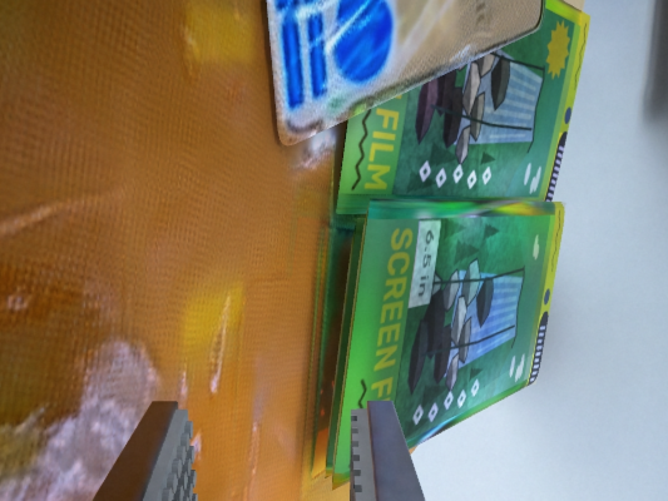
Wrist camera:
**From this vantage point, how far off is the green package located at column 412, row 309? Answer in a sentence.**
The estimated depth of the green package located at column 412, row 309 from the camera is 27.4 cm.

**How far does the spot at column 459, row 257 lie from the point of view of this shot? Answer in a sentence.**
The spot at column 459, row 257 sits 29.9 cm from the camera.

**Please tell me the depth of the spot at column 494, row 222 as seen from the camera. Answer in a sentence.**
From the viewpoint of this photo, the spot at column 494, row 222 is 32.2 cm away.

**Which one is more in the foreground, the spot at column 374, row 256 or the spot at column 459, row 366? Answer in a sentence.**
Between the spot at column 374, row 256 and the spot at column 459, row 366, the one that comes first in depth is the spot at column 374, row 256.

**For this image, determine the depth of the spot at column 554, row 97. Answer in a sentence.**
The camera depth at the spot at column 554, row 97 is 37.4 cm.

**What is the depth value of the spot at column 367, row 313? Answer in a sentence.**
Measured from the camera, the spot at column 367, row 313 is 24.9 cm away.

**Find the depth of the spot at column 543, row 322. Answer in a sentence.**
From where the picture was taken, the spot at column 543, row 322 is about 40.0 cm away.

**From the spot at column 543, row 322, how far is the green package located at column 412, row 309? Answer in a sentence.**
Measured in 3D, the distance from the spot at column 543, row 322 to the green package located at column 412, row 309 is 15.0 cm.

